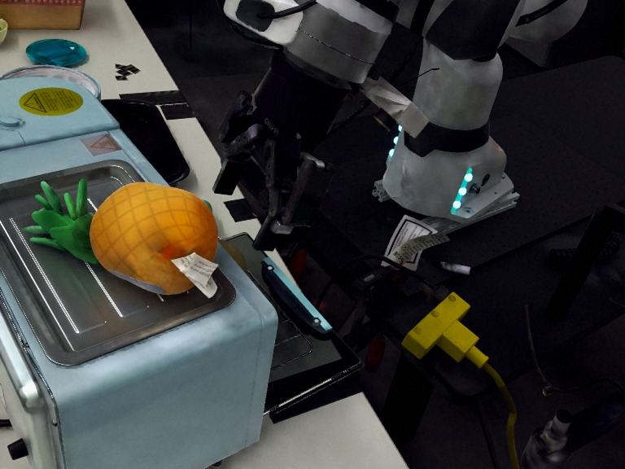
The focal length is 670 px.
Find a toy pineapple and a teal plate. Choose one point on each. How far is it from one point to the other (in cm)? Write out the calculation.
Toy pineapple: at (154, 225), depth ≈ 49.6 cm
Teal plate: at (56, 54), depth ≈ 124.5 cm
Offset across the image ≈ 48.7 cm
Depth offset = 124.5 - 49.6 = 74.9 cm
Total distance = √(offset across the image² + depth offset²) = √(48.7² + 74.9²) = 89.3 cm
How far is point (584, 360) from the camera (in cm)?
191.2
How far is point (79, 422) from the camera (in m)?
0.465
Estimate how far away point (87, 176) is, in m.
0.645
